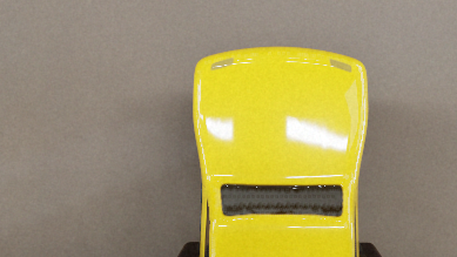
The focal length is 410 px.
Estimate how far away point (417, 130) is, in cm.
17.8
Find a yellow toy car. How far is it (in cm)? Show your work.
Location: (279, 116)
Edges: (201, 178), (358, 178)
Size in the image = 358 - 201 = 157 px
Actual size: about 3.9 cm
Distance = focal length * actual size / size in the image = 410 * 3.9 / 157 = 10.2 cm
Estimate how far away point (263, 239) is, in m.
0.089
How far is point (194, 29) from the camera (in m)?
0.178
